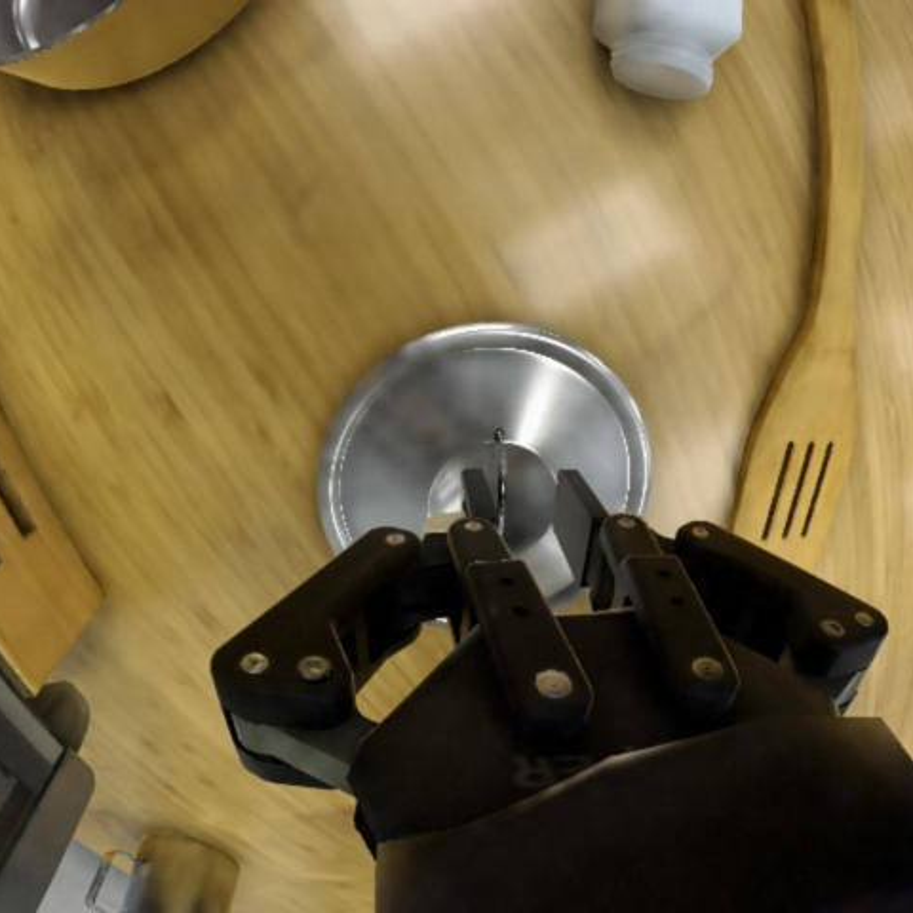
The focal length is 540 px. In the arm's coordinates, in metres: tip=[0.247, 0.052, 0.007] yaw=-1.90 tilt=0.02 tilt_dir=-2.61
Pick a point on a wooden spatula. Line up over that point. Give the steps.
Wooden spatula: at (782, 520)
Spot straight below the gripper: (510, 477)
Gap right in the picture: about 0.122 m
Gap up in the picture: about -0.021 m
Picture right, in the arm's axes = (cos(yaw), sin(yaw)) = (cos(-1.90), sin(-1.90)) = (-0.323, -0.946)
Picture up, in the arm's axes = (-sin(yaw), cos(yaw)) = (0.946, -0.323)
Move = gap right * picture right + gap up * picture up = 0.122 * (-0.323, -0.946) + (-0.021) * (0.946, -0.323) = (-0.059, -0.109) m
Target = tip + move = (0.247, 0.052) + (-0.059, -0.109) = (0.188, -0.057) m
Length of the move = sqrt((-0.059)^2 + (-0.109)^2) = 0.124 m
Lined up to begin with (within 0.02 m)? 0.124 >= 0.02, so no
